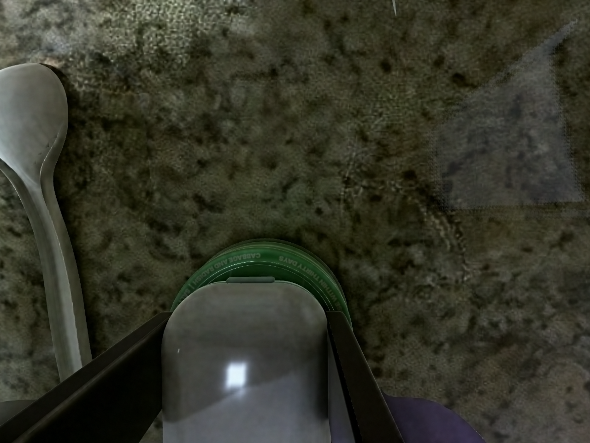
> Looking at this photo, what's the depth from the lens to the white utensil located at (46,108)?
77 millimeters
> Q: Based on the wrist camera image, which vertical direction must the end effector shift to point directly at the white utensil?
up
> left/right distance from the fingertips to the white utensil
left by 88 millimeters
